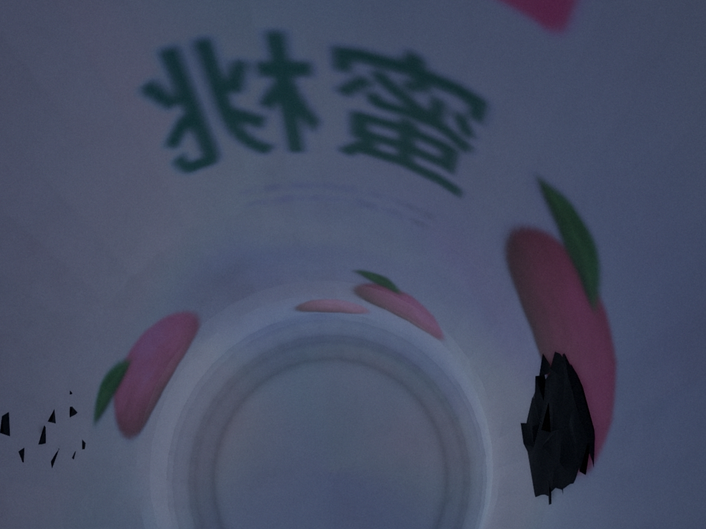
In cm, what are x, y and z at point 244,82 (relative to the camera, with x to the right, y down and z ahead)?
(-1.0, -1.7, 7.3)

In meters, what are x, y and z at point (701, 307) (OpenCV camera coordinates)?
(0.022, 0.003, 0.049)

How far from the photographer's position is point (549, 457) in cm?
8.9

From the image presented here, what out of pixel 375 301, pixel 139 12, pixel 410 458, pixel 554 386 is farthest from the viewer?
pixel 410 458

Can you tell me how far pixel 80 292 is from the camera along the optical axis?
8.9 cm

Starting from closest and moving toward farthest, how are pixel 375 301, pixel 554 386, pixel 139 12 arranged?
pixel 139 12, pixel 554 386, pixel 375 301

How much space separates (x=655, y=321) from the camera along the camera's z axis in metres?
0.056

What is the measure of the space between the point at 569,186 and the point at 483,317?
4.5 cm

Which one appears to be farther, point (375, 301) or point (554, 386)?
point (375, 301)

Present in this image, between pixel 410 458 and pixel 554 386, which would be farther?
pixel 410 458

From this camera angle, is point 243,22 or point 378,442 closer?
point 243,22

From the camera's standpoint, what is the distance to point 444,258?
0.103m

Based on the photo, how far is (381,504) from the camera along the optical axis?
0.157 meters

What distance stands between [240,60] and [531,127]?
0.027m

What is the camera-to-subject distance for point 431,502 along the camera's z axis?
0.519ft

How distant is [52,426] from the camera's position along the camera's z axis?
0.296ft

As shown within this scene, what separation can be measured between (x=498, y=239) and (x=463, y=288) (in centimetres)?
2.2

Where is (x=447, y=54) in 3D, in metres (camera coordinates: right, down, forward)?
(0.008, -0.017, 0.062)

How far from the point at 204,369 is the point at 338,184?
0.225 feet

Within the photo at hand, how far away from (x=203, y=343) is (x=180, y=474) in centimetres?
3.6

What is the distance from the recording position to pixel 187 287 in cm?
11.3

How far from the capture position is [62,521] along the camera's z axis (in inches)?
3.48

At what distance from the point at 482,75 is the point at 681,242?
0.022m
